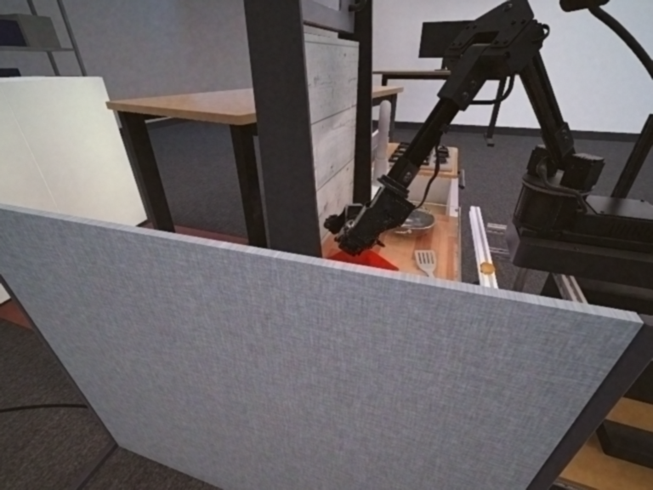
Prompt: camera to the slotted spatula at (x=428, y=269) distance pls
(Unit: inches) No need to be exact.
Response: 21in.

Prompt: Of the spot at pixel (x=373, y=407) and the spot at pixel (x=485, y=397), which has the smaller depth?
Response: The spot at pixel (x=485, y=397).

Prompt: Please report the distance between the lens and the spot at pixel (x=595, y=173). (Unit: inches) No need to be exact.
Response: 18in.

Prompt: distance camera the spot at pixel (x=418, y=260)
(Unit: inches) No need to be exact.
Response: 21in.

